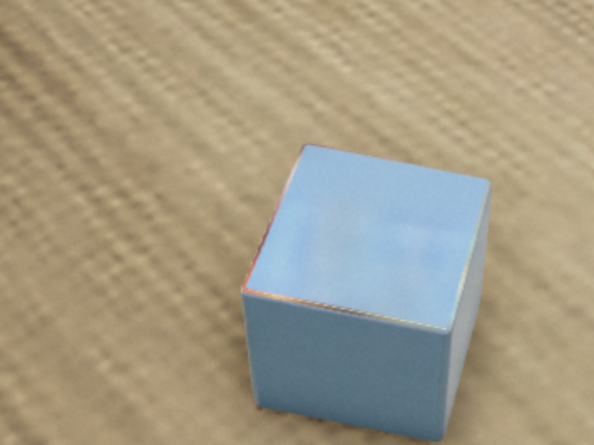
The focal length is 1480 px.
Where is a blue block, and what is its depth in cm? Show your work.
Position in the image: (328, 298)
Endpoints: (335, 421), (387, 159)
Size in the image = √((387 - 335)² + (421 - 159)²) = 267 px
Physical size ≈ 4.0 cm
Depth = focal length · physical size / size in the image = 1480 · 4.0 / 267 = 22.2 cm
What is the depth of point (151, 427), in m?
0.223
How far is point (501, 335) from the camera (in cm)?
23.8
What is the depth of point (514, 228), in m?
0.251
